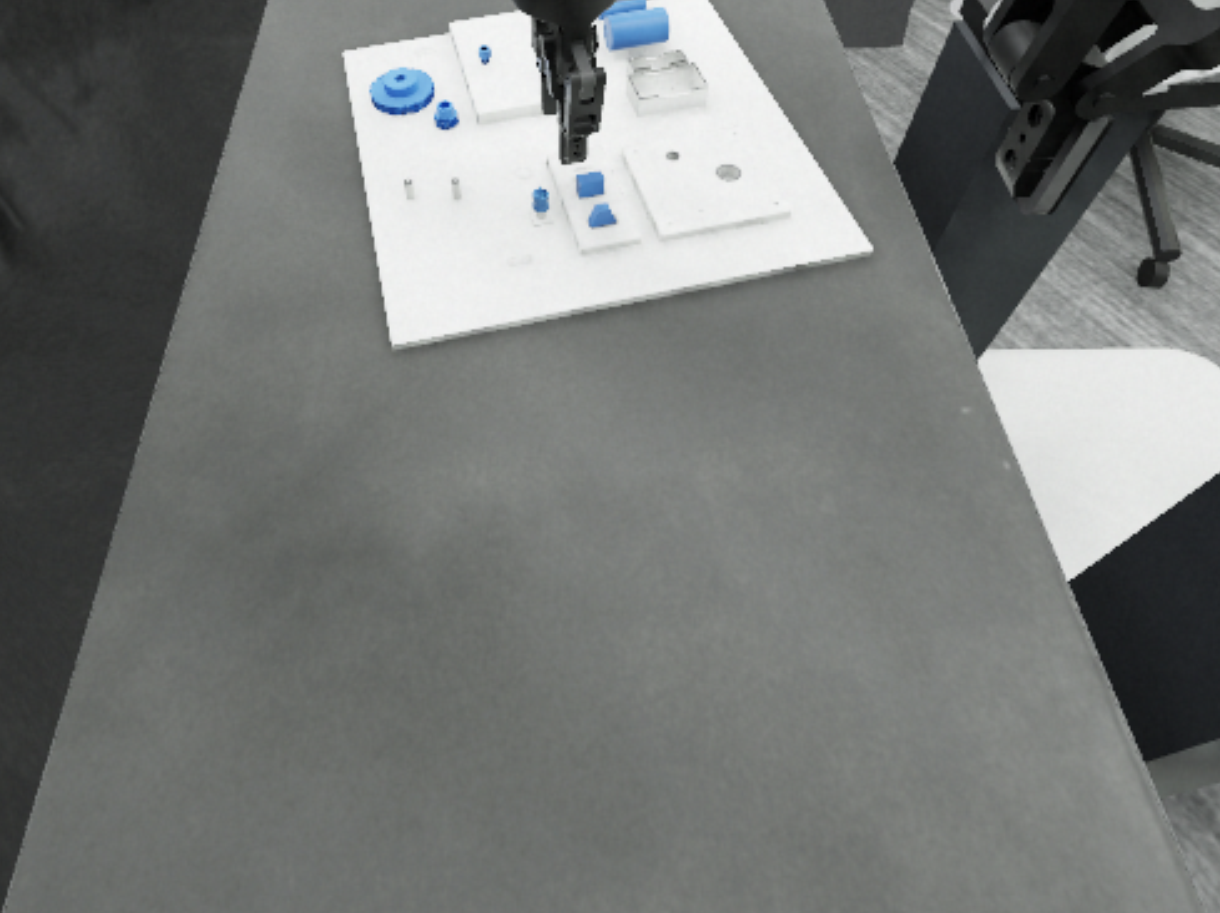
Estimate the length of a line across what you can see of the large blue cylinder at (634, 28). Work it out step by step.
Actual size: about 6.3 cm
Endpoints: (603, 34), (668, 23)
Size in pixels = sqrt((668 - 603)^2 + (34 - 23)^2) = 66 px
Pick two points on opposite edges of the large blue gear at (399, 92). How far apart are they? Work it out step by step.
Actual size: about 6.2 cm
Endpoints: (369, 92), (433, 92)
Size in pixels = 433 - 369 = 64 px
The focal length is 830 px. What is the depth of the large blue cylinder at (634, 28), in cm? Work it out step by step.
Distance from the camera = focal length * actual size / size in pixels = 830 * 6.3 / 66 = 79.2 cm
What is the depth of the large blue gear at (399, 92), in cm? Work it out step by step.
Distance from the camera = focal length * actual size / size in pixels = 830 * 6.2 / 64 = 80.4 cm
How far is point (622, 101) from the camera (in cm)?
77.9
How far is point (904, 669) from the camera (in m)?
0.47
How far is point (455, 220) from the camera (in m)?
0.70
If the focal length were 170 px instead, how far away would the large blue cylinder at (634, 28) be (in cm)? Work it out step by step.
Distance from the camera = focal length * actual size / size in pixels = 170 * 6.3 / 66 = 16.2 cm
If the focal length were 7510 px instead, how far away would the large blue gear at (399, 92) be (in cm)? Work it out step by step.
Distance from the camera = focal length * actual size / size in pixels = 7510 * 6.2 / 64 = 727.5 cm
